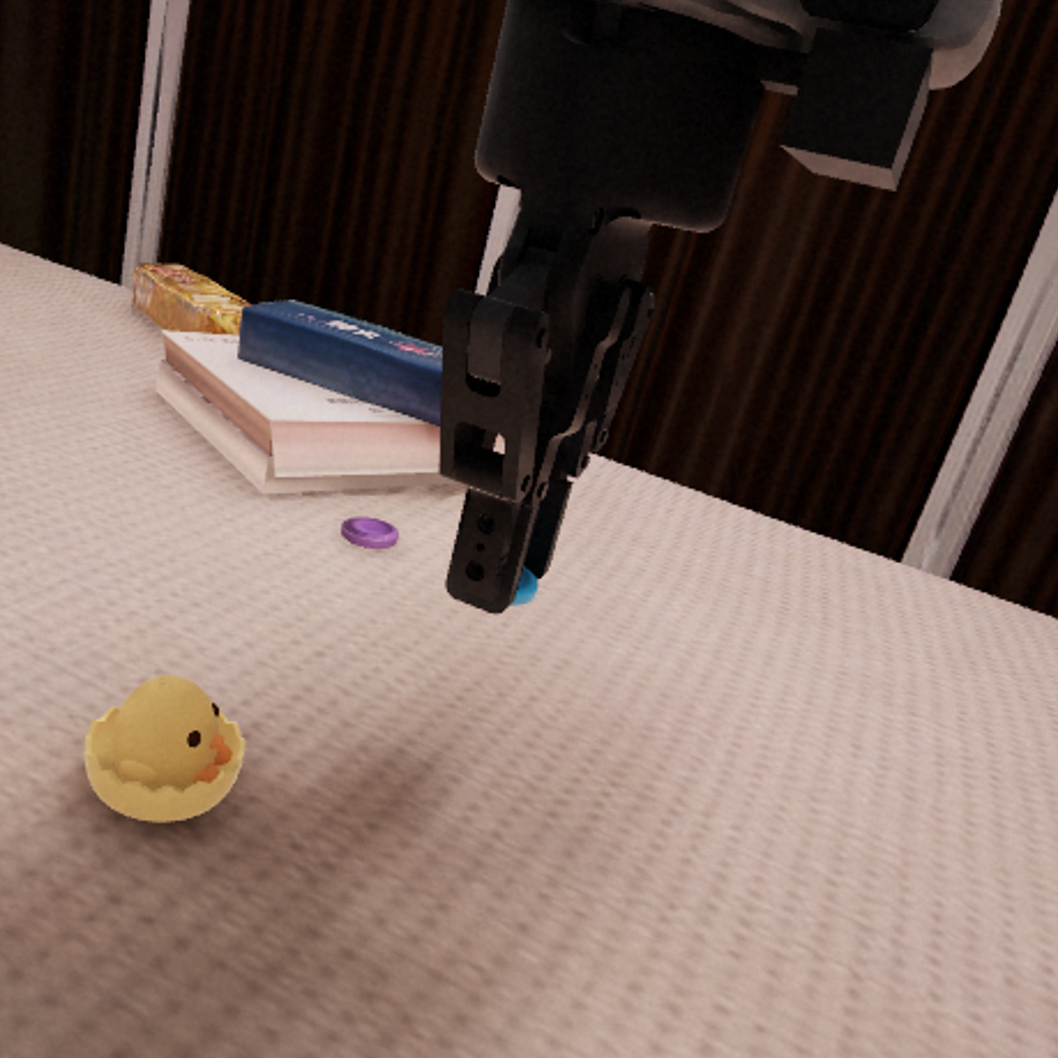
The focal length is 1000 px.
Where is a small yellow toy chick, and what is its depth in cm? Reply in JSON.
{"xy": [160, 711], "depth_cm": 28.7}
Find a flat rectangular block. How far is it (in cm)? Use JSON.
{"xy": [296, 439], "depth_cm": 53.9}
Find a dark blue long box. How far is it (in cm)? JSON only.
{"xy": [372, 349], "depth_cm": 58.7}
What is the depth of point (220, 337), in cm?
66.2
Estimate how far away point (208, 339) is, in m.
0.650
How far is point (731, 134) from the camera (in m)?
0.263
